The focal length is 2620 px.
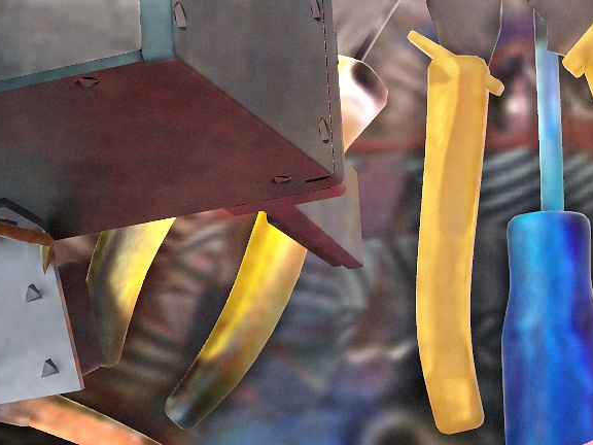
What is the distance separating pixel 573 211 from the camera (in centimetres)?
72.9

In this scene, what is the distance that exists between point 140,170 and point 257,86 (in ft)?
0.115

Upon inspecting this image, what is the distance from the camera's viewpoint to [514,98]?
72.8 cm

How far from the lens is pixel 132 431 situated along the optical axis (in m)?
0.704

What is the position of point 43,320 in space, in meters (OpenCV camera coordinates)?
(-0.053, 0.020, 0.545)

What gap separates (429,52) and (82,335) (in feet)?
0.648

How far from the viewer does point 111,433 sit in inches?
27.60

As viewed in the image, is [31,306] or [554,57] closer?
[31,306]

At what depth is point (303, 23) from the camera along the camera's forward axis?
0.527m

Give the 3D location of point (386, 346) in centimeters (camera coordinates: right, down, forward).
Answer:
(2.5, 3.4, 71.9)

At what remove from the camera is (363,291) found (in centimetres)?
72.3

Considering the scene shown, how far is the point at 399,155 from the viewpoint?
0.727m

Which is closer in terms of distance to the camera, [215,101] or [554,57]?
[215,101]

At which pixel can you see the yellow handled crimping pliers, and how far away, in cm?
[439,294], 70.9 cm

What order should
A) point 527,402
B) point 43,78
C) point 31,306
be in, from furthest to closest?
point 527,402, point 31,306, point 43,78

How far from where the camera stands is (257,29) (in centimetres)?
50.2

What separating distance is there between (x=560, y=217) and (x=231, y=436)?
0.107 metres

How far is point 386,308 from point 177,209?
190mm
